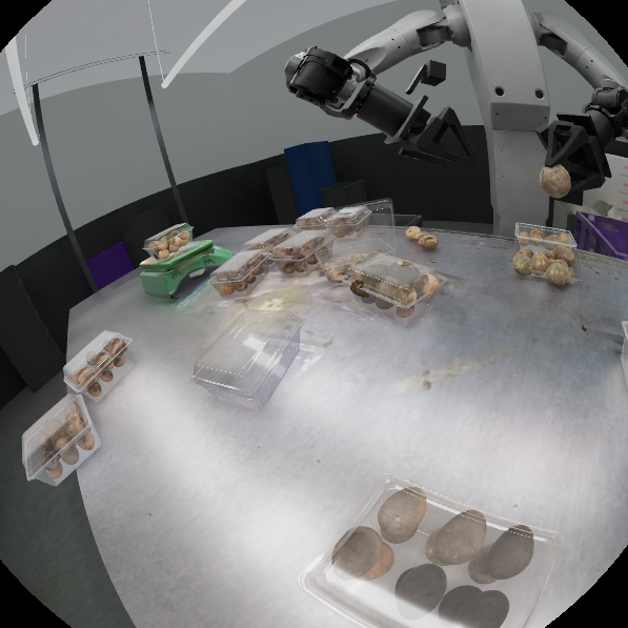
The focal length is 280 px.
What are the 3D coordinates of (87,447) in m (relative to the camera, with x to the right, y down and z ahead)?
(-0.345, 0.209, 0.285)

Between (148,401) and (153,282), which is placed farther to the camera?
(153,282)

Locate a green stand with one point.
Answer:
[157, 272]

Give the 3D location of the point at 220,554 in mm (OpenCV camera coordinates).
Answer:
(-88, 233, 182)

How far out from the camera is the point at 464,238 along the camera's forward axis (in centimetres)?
68.3

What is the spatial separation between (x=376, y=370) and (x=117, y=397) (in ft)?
1.525

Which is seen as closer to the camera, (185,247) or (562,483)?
(562,483)

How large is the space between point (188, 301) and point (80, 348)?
403mm

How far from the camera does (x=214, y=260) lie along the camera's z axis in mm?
827

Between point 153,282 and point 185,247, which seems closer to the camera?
point 153,282

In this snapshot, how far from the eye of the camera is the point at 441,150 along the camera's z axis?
250 mm

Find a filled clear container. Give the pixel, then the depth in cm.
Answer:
(388, 279), 41.2 cm

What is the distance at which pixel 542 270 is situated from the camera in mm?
421

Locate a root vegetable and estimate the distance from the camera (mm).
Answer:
(556, 184), 221 mm

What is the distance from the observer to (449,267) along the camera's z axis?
0.557 meters

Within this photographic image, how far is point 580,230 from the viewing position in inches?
30.38

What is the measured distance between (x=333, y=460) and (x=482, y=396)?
190 millimetres

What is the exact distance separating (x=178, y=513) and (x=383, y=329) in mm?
388

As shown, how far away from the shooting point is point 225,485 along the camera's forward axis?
25.3cm

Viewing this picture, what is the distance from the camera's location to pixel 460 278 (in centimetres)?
51.1
